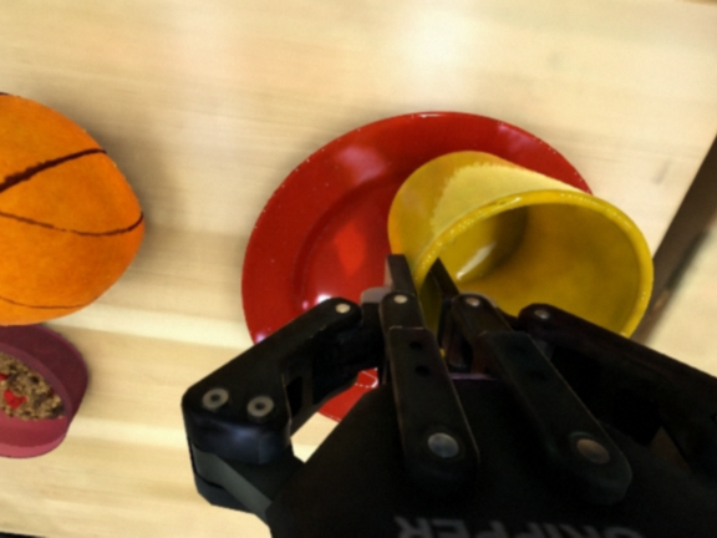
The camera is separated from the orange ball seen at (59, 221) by 188 millimetres.
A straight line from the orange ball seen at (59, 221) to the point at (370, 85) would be 197 millimetres long.
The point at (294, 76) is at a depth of 246 millimetres.
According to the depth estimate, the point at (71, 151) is 199 millimetres from the camera.
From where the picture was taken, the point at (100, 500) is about 401 millimetres away.
